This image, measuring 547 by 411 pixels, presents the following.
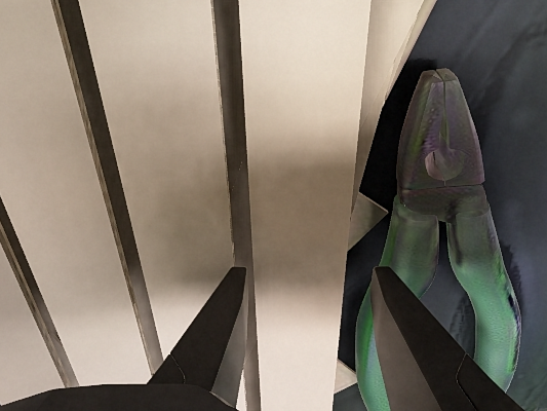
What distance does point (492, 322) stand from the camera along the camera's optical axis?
16.3 centimetres

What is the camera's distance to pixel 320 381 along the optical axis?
0.172 meters

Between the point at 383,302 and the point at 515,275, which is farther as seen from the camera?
the point at 515,275

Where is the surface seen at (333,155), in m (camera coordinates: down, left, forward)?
(-0.012, -0.014, 0.119)

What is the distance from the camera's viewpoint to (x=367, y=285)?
173mm

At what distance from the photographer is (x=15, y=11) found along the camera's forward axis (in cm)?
10.1

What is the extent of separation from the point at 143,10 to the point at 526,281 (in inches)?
5.89

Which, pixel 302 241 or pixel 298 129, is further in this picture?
pixel 302 241

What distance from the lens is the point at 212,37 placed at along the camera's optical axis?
0.103 meters

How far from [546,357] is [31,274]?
0.193 metres

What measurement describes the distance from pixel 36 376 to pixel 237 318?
104mm

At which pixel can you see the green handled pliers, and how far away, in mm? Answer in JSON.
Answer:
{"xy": [432, 111], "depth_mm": 119}

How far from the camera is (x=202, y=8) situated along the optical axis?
10.0 centimetres

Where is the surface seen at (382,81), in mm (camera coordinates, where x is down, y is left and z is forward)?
(-30, -27, 120)

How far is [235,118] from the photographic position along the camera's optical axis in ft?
0.418

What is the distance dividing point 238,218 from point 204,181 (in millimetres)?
25

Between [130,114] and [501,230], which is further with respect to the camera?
[501,230]

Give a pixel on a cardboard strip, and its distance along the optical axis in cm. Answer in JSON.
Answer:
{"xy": [307, 107], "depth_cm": 11.1}

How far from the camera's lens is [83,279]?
145mm
